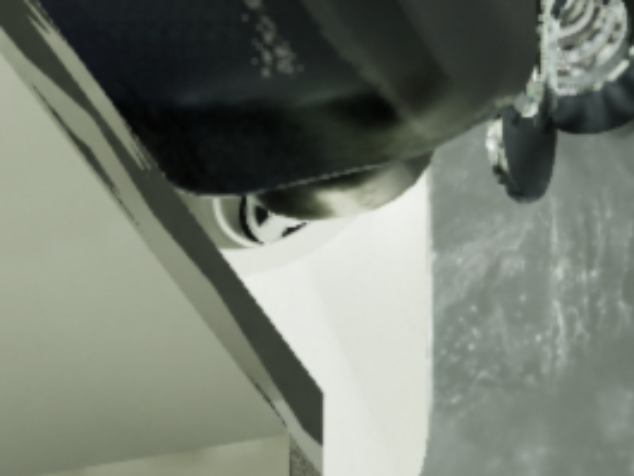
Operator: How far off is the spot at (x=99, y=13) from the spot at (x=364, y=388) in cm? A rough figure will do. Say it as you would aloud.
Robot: sixty-three centimetres
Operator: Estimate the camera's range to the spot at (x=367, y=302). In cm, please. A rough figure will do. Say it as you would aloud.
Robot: one hundred fifty-eight centimetres
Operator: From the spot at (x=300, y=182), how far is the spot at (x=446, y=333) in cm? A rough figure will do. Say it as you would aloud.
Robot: thirty-seven centimetres
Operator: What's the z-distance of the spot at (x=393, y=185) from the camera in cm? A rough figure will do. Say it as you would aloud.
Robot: one hundred seven centimetres
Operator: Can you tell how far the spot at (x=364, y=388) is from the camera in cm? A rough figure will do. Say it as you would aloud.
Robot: one hundred fifty-seven centimetres
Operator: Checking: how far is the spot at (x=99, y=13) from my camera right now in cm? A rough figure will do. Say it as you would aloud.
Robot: ninety-five centimetres
